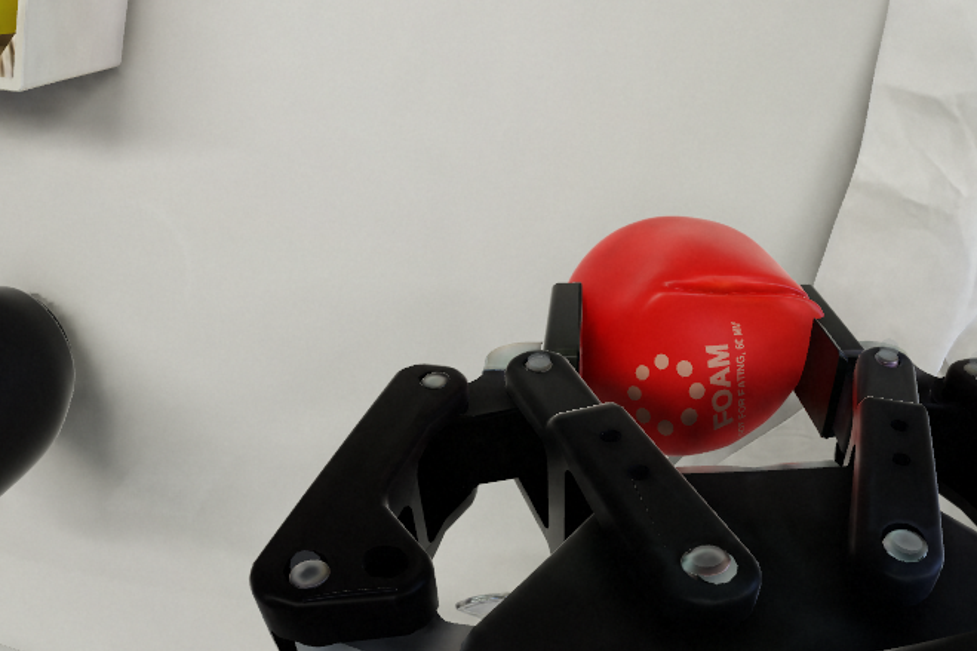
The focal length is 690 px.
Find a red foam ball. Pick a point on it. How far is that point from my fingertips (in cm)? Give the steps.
Where the fingertips would meet: pixel (680, 310), depth ≈ 17.3 cm
Red foam ball: pixel (747, 324), depth ≈ 14.7 cm
Forward = object depth - fingertip depth = 14.7 - 17.3 = -2.6 cm
Right of the fingertips ≈ 1.1 cm
Down from the fingertips ≈ 0.3 cm
Distance = √(forward² + right² + down²) = √((-2.6)² + 1.1² + 0.3²) = 2.8 cm
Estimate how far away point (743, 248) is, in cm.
15.5
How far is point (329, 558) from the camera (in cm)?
7.8
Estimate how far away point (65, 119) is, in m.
0.227
